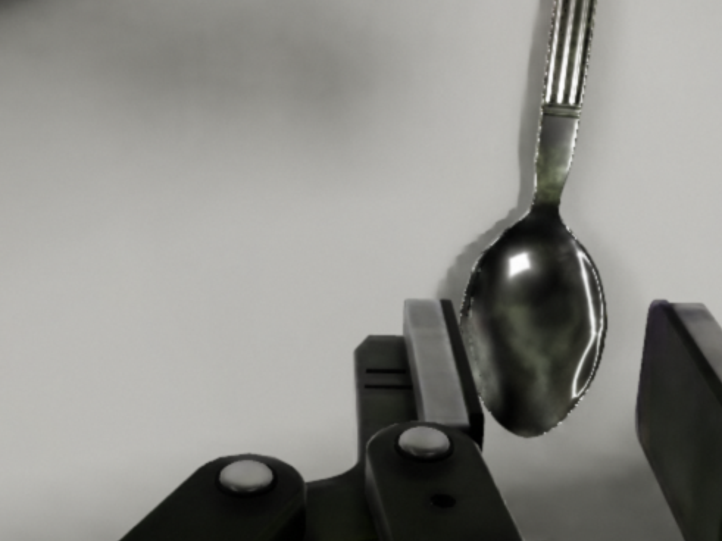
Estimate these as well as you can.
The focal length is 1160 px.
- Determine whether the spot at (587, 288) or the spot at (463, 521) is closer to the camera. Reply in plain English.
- In the comparison between the spot at (587, 288) and the spot at (463, 521), the closer to the camera is the spot at (463, 521).
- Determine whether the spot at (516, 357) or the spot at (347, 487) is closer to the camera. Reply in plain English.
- In the comparison between the spot at (516, 357) and the spot at (347, 487), the closer to the camera is the spot at (347, 487).
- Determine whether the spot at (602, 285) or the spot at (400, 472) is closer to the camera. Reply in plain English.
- In the comparison between the spot at (602, 285) and the spot at (400, 472), the closer to the camera is the spot at (400, 472).
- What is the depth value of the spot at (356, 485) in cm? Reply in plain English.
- The scene depth at the spot at (356, 485) is 12.4 centimeters.
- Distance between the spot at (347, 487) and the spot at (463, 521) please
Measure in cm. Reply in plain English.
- Taking depth into account, the spot at (347, 487) and the spot at (463, 521) are 1.9 centimeters apart.
